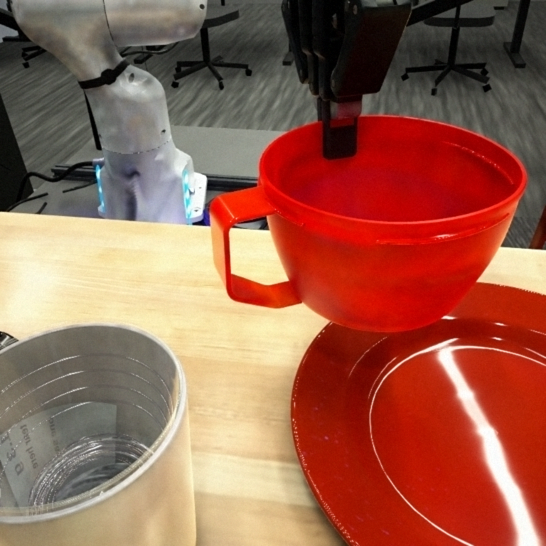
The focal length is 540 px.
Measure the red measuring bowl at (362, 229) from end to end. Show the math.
True size ≈ 13.1 cm
Edges: (241, 190), (498, 248)
Apparent size = √((498 - 241)² + (248 - 190)²) = 263 px
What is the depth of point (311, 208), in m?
0.249
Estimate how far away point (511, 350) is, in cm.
39.6
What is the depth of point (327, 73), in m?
0.314
